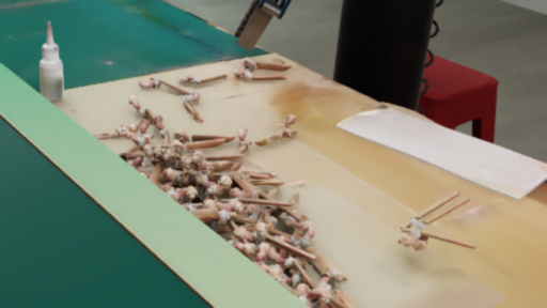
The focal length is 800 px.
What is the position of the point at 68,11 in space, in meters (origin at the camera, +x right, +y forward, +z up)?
(-0.299, 1.164, 0.209)

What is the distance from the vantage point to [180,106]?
87.6 cm

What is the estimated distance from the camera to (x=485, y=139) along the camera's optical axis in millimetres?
1929

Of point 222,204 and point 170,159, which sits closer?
point 222,204

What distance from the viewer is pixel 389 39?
1318mm

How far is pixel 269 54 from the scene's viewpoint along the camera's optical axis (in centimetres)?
106.0

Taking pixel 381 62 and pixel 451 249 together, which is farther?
pixel 381 62

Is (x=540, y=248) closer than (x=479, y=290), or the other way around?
(x=479, y=290)

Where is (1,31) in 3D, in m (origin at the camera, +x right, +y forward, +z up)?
(-0.362, 1.059, 0.163)

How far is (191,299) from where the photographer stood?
421 mm

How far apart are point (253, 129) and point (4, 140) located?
0.32 metres

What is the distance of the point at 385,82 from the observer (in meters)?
1.35

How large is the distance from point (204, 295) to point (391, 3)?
956mm

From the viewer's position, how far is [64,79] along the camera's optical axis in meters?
0.92

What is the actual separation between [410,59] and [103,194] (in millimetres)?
922

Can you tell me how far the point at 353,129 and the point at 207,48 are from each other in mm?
299

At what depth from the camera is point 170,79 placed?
0.95m
